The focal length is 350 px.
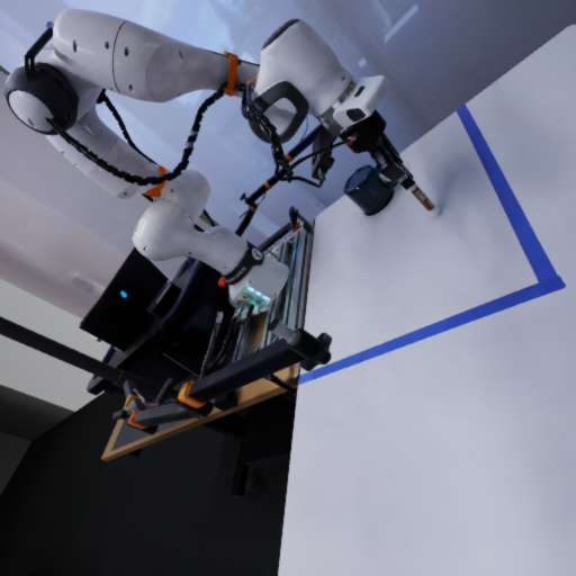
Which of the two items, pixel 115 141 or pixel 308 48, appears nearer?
pixel 308 48

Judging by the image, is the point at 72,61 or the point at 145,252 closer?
the point at 72,61

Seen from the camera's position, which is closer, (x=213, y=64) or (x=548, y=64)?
(x=213, y=64)

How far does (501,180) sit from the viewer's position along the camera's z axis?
0.670m

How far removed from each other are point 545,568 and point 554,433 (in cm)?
13.3

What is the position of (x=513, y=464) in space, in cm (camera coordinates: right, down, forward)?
(26.6, 20.8, 41.7)

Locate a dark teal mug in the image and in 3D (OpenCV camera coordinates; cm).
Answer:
(375, 188), at (21.9, -25.0, 89.0)

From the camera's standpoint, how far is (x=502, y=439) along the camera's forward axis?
1.443 ft

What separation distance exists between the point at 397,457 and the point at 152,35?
2.478ft

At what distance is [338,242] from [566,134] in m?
0.535

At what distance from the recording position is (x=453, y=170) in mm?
791

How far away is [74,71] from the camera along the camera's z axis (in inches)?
22.64

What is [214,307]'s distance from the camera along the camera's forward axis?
1.121m

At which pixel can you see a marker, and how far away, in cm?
[430, 206], 73.0 cm

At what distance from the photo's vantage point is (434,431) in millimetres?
508

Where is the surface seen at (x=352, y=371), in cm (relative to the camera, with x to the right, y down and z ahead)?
(12.6, 16.4, 69.1)

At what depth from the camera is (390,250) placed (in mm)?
806

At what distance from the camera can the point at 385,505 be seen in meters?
0.504

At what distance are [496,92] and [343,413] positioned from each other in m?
0.807
